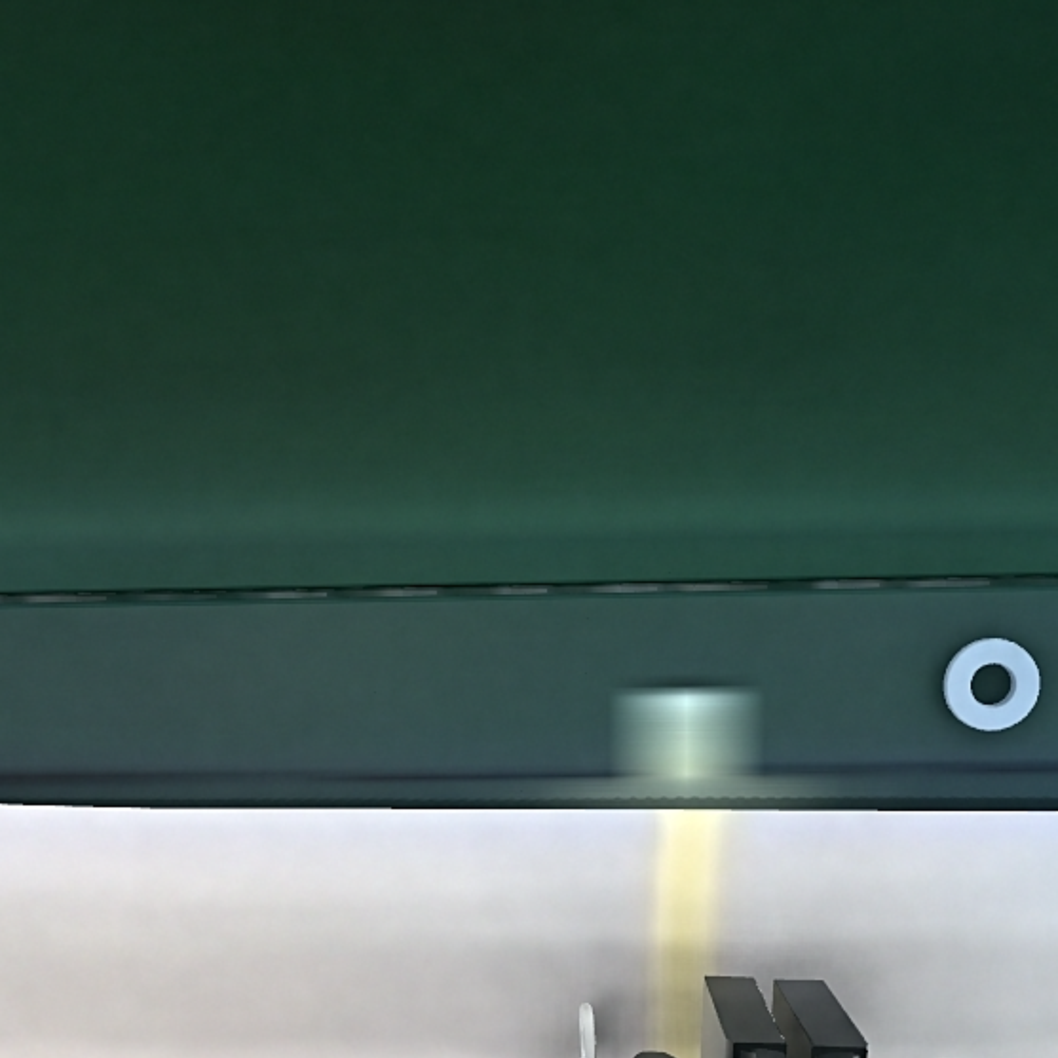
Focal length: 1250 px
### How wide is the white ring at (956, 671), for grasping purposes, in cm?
1.4

